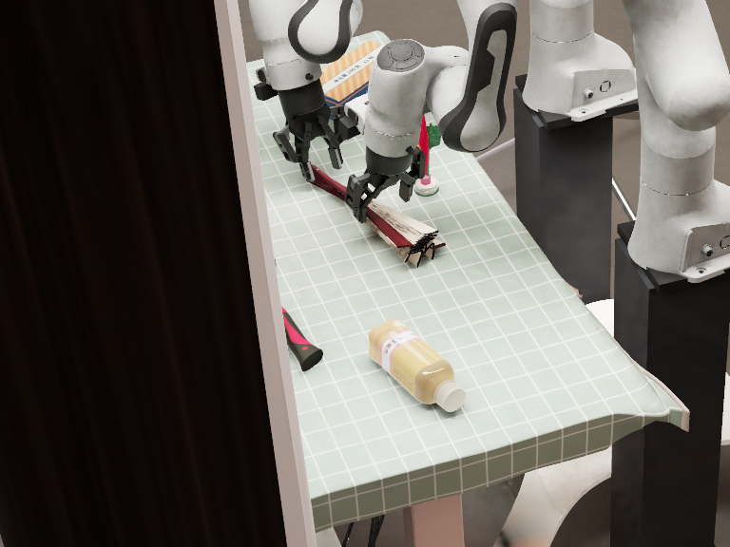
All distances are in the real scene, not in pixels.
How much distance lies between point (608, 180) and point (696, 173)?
59.2 cm

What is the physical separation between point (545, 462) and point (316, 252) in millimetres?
568

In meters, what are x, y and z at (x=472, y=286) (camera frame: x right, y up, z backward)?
(0.169, -0.020, -2.610)

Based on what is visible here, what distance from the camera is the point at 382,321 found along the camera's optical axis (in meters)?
2.557

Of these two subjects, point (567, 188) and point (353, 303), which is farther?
point (567, 188)

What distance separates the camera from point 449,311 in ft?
8.416

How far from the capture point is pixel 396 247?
8.586ft

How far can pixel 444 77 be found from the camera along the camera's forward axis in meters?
2.504

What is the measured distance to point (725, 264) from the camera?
257.5 cm

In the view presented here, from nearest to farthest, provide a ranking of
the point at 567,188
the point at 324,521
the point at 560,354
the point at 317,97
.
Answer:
the point at 324,521, the point at 560,354, the point at 317,97, the point at 567,188

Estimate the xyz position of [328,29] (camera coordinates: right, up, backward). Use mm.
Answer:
(-57, 381, -2609)

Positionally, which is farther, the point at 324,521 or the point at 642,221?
the point at 642,221

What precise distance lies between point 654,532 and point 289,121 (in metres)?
0.954

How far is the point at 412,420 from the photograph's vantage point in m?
2.373

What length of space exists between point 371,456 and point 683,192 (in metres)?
0.628

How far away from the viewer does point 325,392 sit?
2.436 m

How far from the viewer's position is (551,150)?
9.845ft
